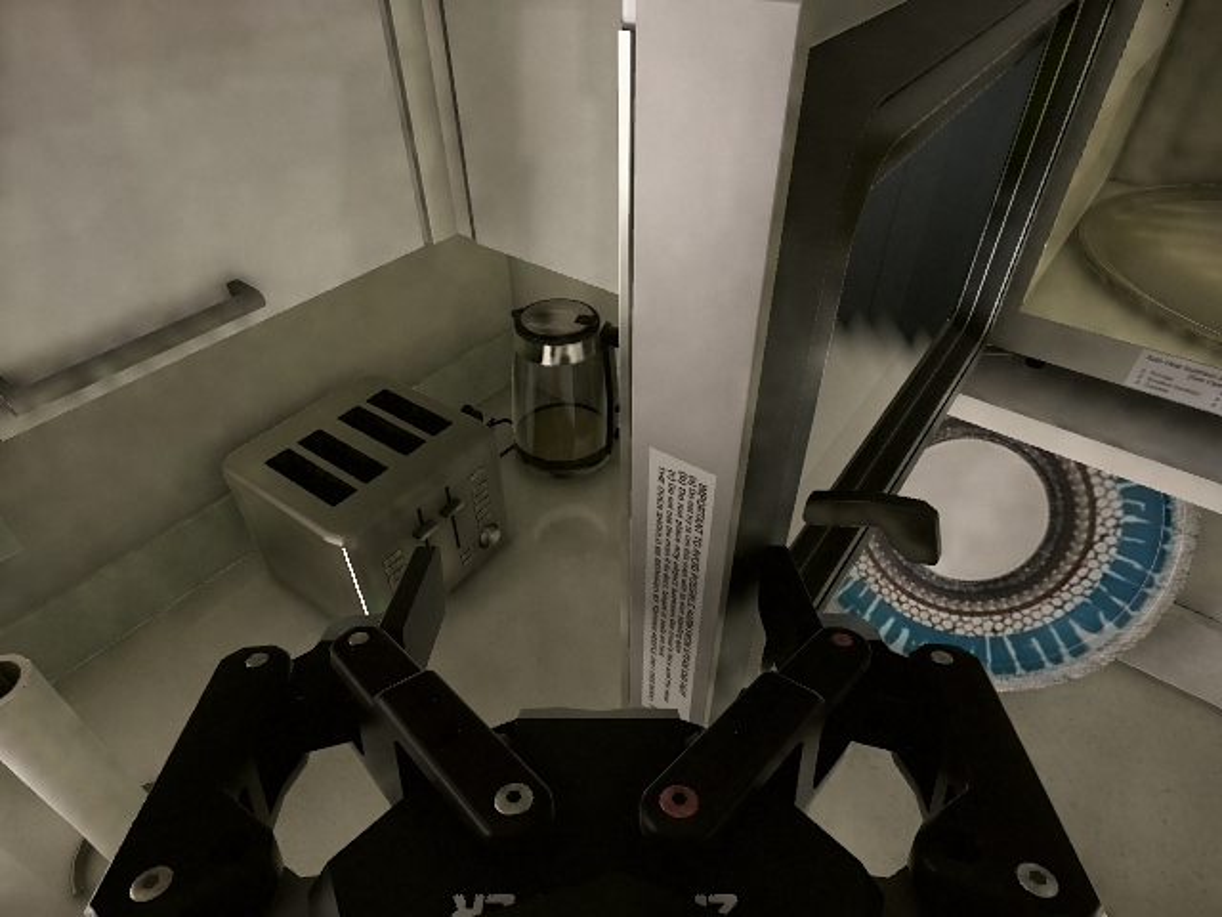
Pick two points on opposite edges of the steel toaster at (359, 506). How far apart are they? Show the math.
Actual size ≈ 36.3 cm
Opposite edges: (261, 556), (496, 439)
Size in pixels = √((496 - 261)² + (556 - 439)²) = 263 px
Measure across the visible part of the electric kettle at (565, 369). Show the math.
Actual size ≈ 26.9 cm
Opposite edges: (564, 298), (567, 469)
Size in pixels = √((567 - 564)² + (469 - 298)²) = 171 px
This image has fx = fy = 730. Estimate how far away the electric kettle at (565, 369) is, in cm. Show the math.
Depth = focal length · actual size / size in pixels = 730 · 26.9 / 171 = 114.8 cm
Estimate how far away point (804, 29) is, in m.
0.093
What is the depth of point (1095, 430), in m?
0.456
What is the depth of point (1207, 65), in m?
0.584
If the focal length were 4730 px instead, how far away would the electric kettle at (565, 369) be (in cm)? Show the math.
Depth = focal length · actual size / size in pixels = 4730 · 26.9 / 171 = 744.1 cm
